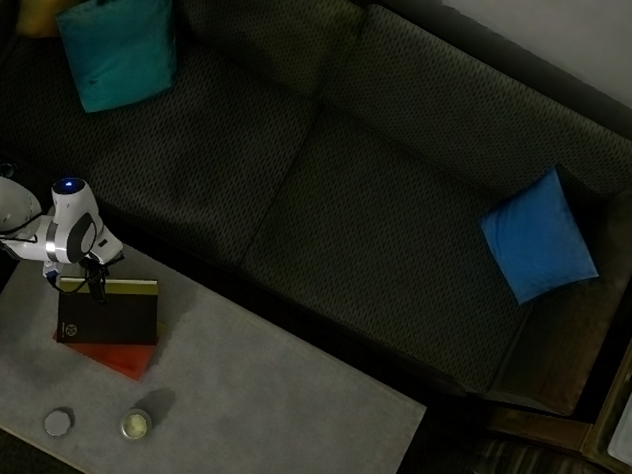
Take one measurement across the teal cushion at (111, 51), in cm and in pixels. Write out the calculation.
Real span ≈ 29.2 cm
Opposite edges: (69, 64), (175, 33)
Span in the image = √((175 − 69)² + (64 − 33)²) = 110 px
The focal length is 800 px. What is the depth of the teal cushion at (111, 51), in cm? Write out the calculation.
Distance = focal length × real span ÷ span in the image = 800 × 29.2 ÷ 110 = 212.4 cm
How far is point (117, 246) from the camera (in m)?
1.759
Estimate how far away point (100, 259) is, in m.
1.738
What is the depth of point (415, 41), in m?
1.895
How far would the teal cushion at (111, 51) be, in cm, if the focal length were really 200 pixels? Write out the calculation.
Distance = focal length × real span ÷ span in the image = 200 × 29.2 ÷ 110 = 53.1 cm
